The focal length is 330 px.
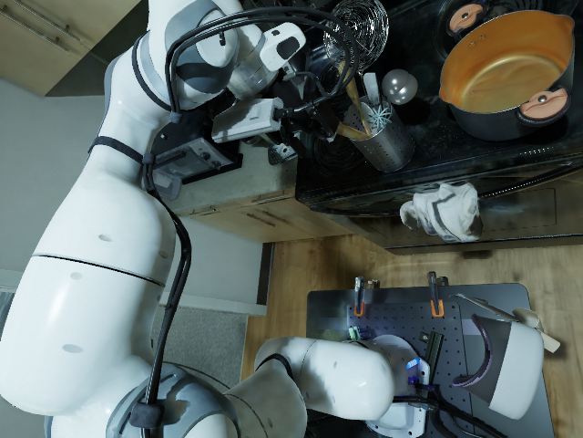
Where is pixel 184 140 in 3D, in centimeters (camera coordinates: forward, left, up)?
(129.8, 41.9, 30.5)

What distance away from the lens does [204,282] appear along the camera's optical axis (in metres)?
1.84

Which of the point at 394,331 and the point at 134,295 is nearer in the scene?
the point at 134,295

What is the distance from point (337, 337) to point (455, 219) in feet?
1.55

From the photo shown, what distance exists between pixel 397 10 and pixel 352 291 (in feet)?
2.86

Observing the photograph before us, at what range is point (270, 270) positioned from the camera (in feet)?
7.43

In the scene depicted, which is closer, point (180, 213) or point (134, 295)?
point (134, 295)

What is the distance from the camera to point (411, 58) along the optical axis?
955 millimetres

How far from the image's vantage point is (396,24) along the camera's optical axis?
1.02 m

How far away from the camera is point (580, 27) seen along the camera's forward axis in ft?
2.31

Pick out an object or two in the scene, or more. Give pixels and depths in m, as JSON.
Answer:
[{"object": "white striped towel", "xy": [455, 214], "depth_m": 0.807}, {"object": "whisk", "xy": [376, 116], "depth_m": 0.692}, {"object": "wire skimmer", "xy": [336, 10], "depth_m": 0.725}, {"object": "ladle", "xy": [390, 83], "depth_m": 0.697}, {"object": "cabinet door", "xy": [227, 219], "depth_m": 1.753}]

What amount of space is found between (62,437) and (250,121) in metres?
0.39

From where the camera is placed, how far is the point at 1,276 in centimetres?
115.2

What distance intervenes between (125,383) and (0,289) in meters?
1.31

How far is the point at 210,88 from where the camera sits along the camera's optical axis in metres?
0.38

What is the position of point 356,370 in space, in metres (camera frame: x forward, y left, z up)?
(0.488, -0.096, -0.223)

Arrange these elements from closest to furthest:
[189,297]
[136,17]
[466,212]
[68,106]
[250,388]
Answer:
[250,388]
[466,212]
[136,17]
[68,106]
[189,297]

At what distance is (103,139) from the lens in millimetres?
386
